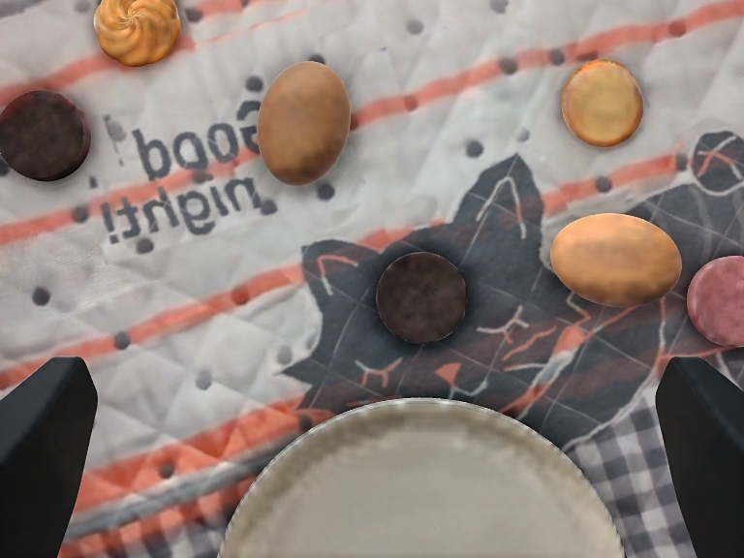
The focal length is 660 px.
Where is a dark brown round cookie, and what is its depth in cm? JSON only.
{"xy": [405, 292], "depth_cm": 32.8}
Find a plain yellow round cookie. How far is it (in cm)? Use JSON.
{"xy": [591, 108], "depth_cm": 33.0}
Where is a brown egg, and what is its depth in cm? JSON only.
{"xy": [299, 148], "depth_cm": 30.0}
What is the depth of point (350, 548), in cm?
33.0
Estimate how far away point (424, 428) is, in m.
0.33
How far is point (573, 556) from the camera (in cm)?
32.6
